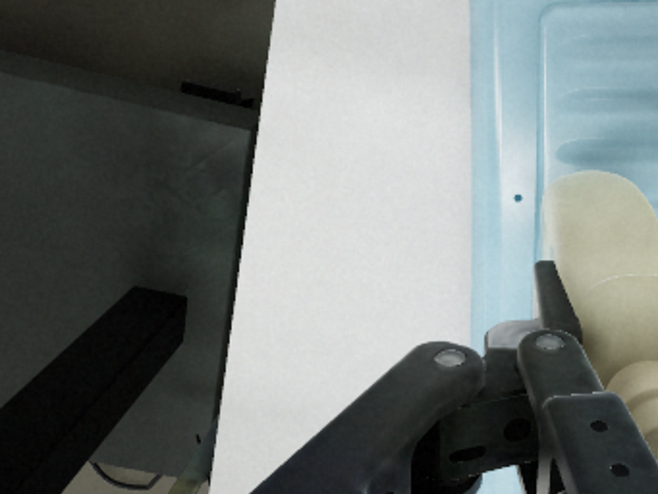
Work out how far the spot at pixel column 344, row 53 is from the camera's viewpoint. about 0.306 m
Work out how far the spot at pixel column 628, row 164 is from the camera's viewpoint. about 0.199 m
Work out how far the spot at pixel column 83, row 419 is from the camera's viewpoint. about 0.725 m
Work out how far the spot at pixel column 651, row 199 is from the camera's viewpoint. about 0.203 m
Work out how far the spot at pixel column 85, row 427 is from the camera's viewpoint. about 0.734 m
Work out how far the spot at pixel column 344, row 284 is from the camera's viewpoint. about 0.354 m
